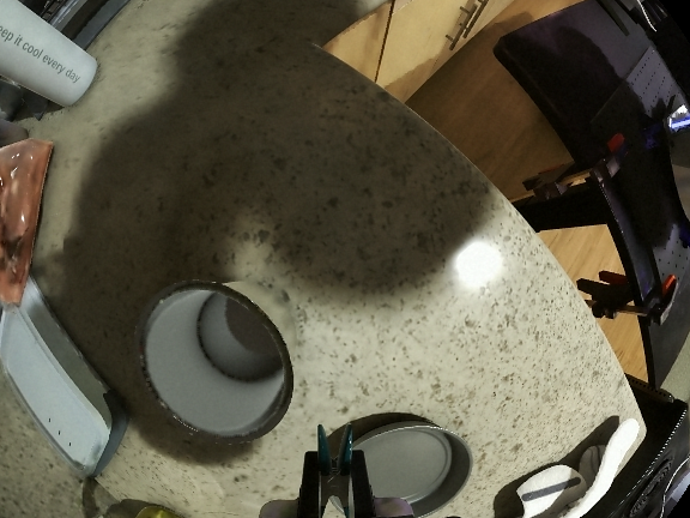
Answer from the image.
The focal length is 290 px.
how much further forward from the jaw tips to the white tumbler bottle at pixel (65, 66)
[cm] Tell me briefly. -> 7.8 cm.
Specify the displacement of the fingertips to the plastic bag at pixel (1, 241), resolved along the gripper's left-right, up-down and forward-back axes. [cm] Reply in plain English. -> Looks like 38.1 cm to the left, 10.8 cm up and 8.3 cm forward.
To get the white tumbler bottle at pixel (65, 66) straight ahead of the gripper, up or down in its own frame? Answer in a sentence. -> For pointing at the white tumbler bottle at pixel (65, 66), the required vertical shift in the end effector's frame is up.
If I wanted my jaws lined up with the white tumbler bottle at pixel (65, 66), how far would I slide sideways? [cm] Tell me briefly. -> Just about 28.9 cm to the left.
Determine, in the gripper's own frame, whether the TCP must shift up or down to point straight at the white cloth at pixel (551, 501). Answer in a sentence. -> In the end effector's frame, the vertical direction toward the white cloth at pixel (551, 501) is down.
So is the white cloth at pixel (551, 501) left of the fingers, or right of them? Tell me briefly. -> The white cloth at pixel (551, 501)? right.
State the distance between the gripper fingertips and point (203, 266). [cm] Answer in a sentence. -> I'd put it at 18.2 cm.
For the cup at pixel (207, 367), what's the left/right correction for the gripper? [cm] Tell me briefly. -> Maybe 10.3 cm to the left.
